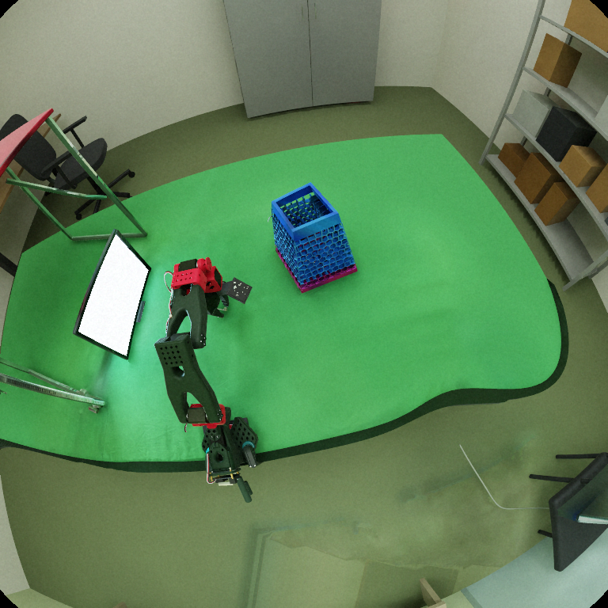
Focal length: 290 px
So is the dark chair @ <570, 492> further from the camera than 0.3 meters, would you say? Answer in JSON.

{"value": true}

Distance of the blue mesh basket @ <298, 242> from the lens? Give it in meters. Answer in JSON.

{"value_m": 0.513}

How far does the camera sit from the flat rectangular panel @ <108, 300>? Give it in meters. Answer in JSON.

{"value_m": 0.509}

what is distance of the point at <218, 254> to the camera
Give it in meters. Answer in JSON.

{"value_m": 0.679}

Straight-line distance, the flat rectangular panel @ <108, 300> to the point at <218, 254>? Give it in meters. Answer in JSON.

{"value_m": 0.287}

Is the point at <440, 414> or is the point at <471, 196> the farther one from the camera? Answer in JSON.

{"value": "point at <440, 414>"}

